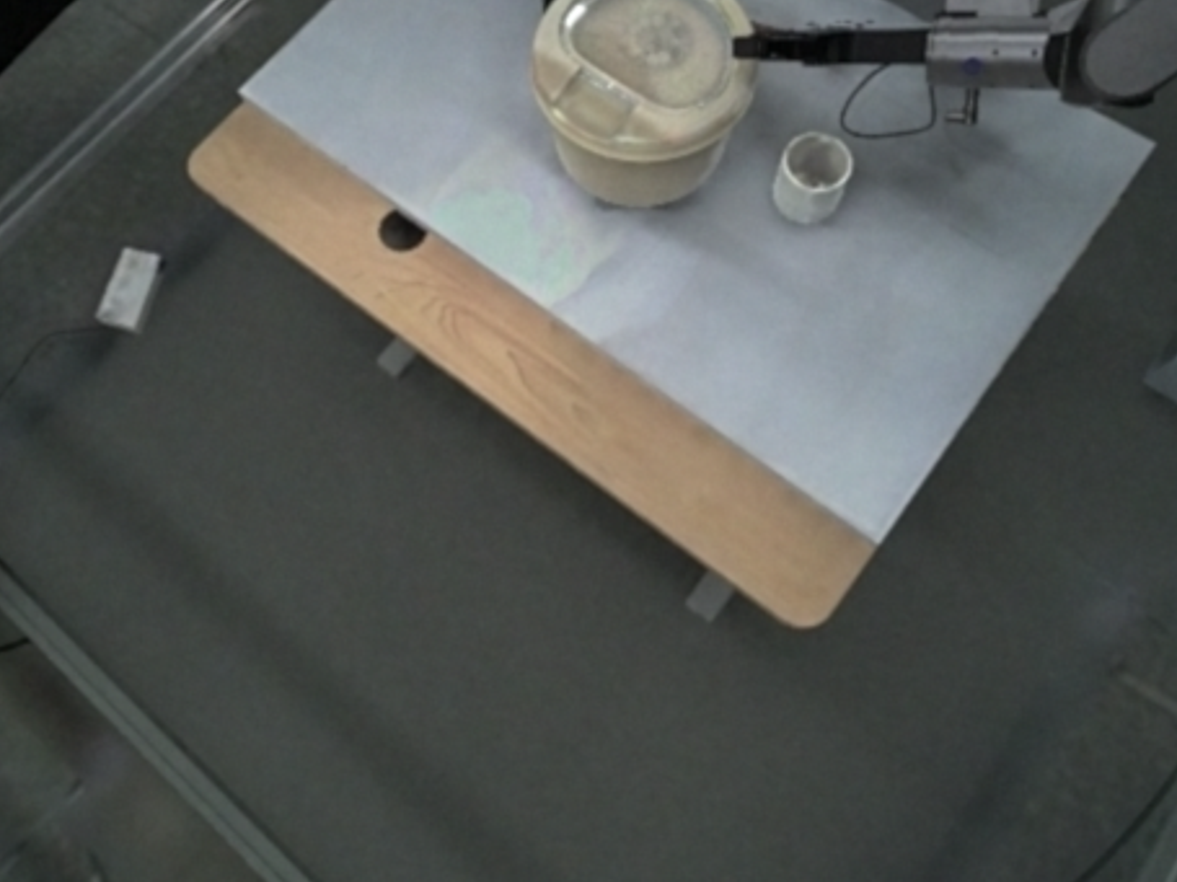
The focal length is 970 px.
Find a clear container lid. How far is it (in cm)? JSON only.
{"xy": [660, 27], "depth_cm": 86.8}
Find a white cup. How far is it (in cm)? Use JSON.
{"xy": [808, 164], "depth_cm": 95.9}
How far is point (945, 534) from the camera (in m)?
1.48
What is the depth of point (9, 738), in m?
1.45
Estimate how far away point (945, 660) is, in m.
1.41
